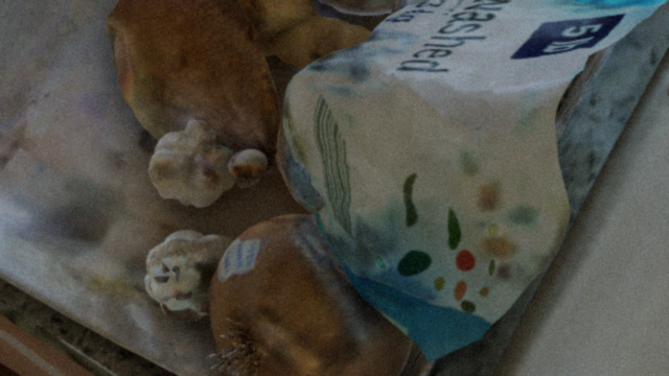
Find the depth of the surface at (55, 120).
0.555 meters

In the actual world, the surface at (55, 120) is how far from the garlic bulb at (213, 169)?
0.101 meters

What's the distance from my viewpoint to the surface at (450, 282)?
0.428 meters

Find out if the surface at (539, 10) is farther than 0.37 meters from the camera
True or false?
True

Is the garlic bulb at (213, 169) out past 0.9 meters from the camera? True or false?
False

